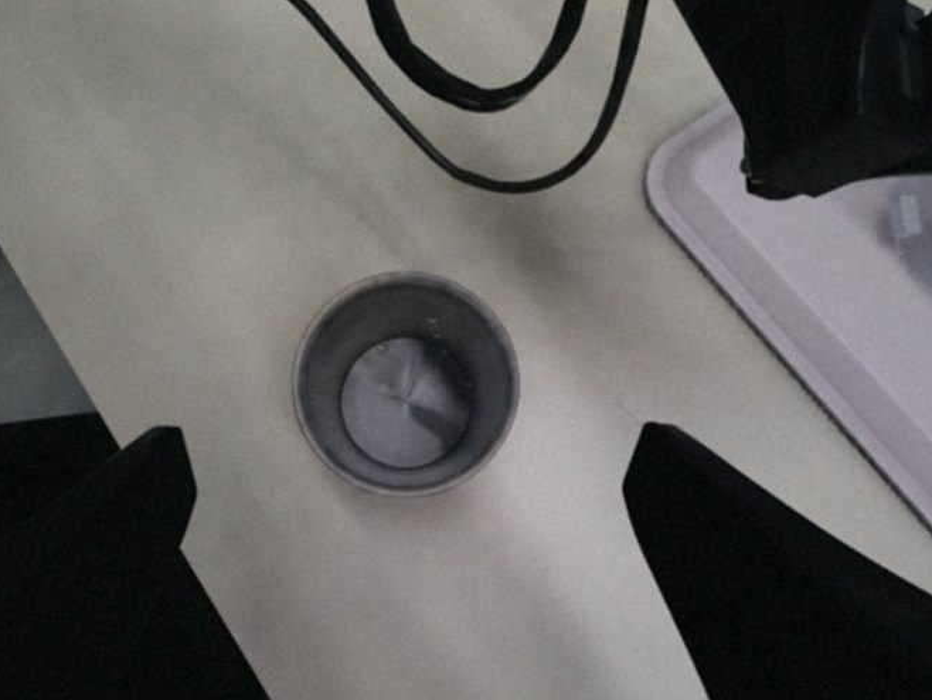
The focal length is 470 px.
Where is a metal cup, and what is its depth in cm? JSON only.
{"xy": [378, 403], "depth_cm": 21.5}
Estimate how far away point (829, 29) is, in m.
0.10
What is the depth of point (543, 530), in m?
0.21
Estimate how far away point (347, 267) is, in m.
0.24
